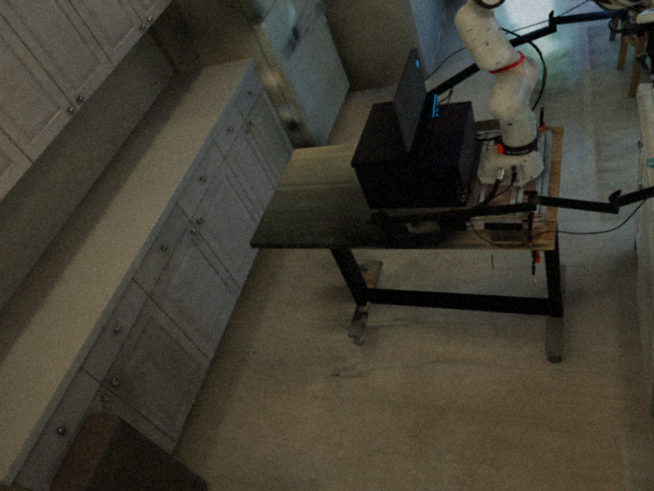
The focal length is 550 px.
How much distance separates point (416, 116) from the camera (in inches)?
77.05

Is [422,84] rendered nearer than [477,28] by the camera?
No

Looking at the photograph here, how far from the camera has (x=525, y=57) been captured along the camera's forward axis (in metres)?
1.704

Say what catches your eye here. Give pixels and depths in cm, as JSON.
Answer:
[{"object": "laptop", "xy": [406, 116], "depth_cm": 184.6}]

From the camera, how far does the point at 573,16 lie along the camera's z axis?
2135 millimetres

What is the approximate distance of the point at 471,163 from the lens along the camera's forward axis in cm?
205.0

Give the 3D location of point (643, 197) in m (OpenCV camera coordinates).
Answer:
(0.874, -0.132, 1.520)

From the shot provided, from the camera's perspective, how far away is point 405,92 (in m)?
1.831

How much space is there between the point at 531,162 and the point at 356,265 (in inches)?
42.40

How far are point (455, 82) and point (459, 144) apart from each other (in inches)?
19.62

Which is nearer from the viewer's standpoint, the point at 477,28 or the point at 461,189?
the point at 477,28

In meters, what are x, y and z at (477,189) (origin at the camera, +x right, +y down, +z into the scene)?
(0.543, -0.199, 1.975)

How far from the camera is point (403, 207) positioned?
6.821 feet

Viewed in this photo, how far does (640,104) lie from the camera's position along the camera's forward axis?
6.553 ft

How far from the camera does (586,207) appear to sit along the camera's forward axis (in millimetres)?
1590

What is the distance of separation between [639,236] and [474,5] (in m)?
1.404

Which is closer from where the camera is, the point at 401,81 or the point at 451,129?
the point at 401,81

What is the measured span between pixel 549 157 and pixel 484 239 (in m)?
0.444
